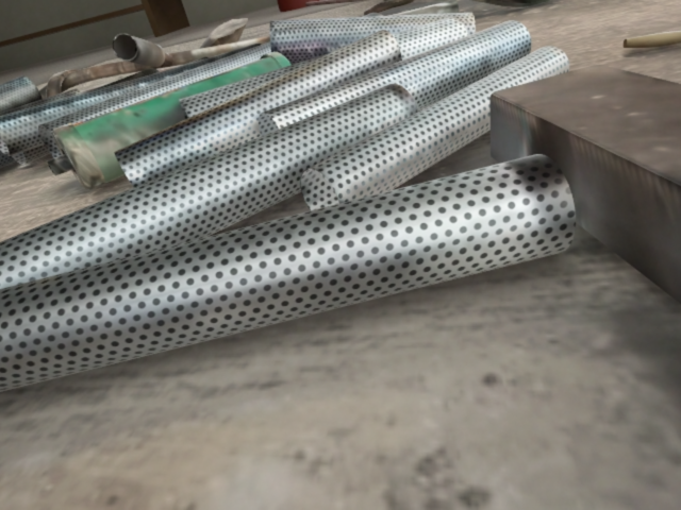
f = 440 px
By my estimate, the perforated tube at pixel (70, 327) is 15.5 cm from the camera.
The Euclidean distance from the spot at (404, 70) to the perforated tube at pixel (70, 327) measures 29.2 cm.
The range from the camera to the spot at (250, 170) is 24.7 cm.
